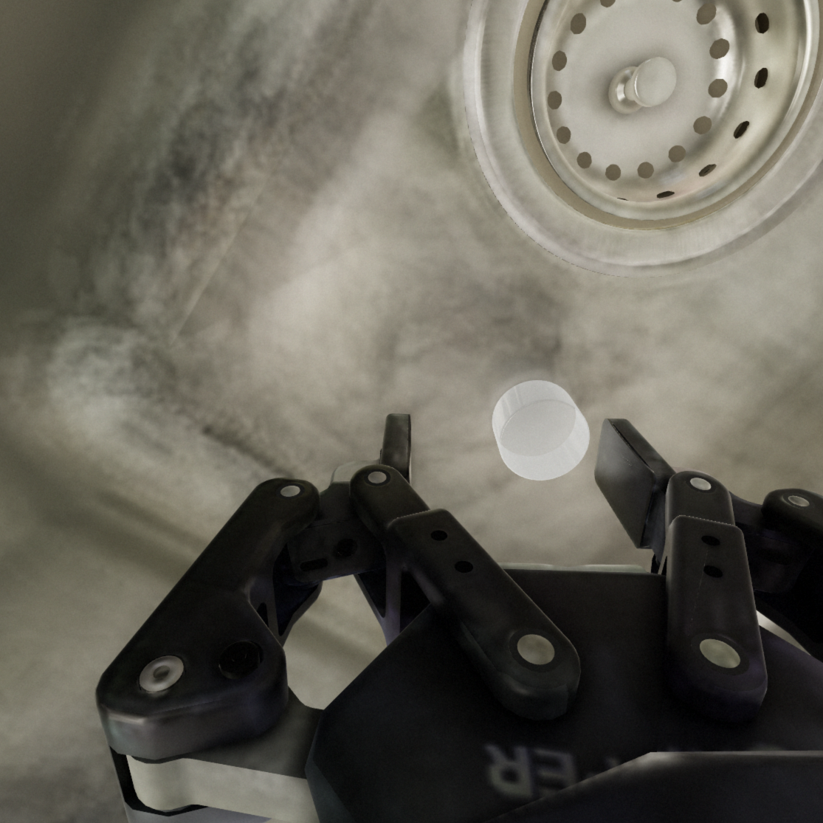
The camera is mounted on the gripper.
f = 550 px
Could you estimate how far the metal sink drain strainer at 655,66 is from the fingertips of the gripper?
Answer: 11.7 cm
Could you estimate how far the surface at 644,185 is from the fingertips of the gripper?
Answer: 10.2 cm
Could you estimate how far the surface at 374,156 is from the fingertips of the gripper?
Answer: 9.2 cm
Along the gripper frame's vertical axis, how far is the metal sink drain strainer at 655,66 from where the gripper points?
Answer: 10.4 cm up
